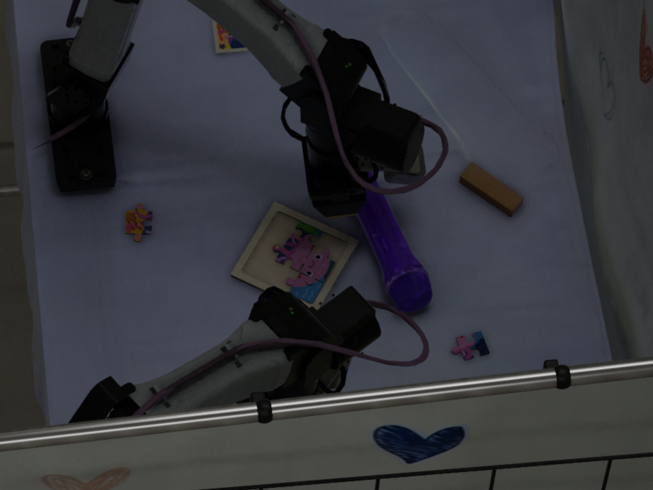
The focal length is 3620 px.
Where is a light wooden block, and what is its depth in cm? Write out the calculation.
Pixel: (484, 188)
Edge pixels: (463, 171), (518, 208)
Size in pixels = sqrt((518 - 463)^2 + (208 - 171)^2) = 66 px
True size ≈ 7.7 cm
Distance from the camera = focal length * true size / size in pixels = 3620 * 7.7 / 66 = 422.3 cm
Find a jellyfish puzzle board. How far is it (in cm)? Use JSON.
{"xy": [285, 220], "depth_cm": 413.0}
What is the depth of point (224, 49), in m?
4.242
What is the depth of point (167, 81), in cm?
422.3
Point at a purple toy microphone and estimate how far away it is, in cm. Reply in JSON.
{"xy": [376, 218], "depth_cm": 408.9}
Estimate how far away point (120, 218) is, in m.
4.134
